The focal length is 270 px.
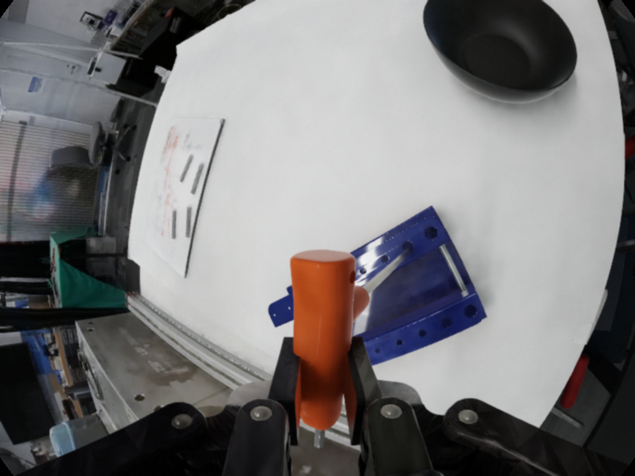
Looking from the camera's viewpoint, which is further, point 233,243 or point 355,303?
point 233,243

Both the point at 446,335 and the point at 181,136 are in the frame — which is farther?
the point at 181,136

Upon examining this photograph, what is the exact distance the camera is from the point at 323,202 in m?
0.33

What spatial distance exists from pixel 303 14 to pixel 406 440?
511 millimetres

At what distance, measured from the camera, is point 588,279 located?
0.17 metres

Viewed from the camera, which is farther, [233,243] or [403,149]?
[233,243]

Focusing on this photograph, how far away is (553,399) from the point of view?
0.18 m

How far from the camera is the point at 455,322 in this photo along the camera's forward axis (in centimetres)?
18.2

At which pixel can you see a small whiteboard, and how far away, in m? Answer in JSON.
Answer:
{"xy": [170, 188], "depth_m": 0.487}

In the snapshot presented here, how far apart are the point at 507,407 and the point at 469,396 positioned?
0.183 ft

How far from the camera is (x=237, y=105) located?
405mm

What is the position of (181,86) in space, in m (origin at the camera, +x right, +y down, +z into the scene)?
(-0.323, -0.360, 0.503)

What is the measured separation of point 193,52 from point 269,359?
2.253ft

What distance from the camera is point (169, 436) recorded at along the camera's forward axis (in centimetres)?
4.0

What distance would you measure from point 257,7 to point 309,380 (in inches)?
23.33

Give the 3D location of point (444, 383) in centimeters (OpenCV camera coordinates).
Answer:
(14.8, 17.0, 25.3)

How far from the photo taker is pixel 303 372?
81 mm

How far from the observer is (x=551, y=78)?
0.17 meters
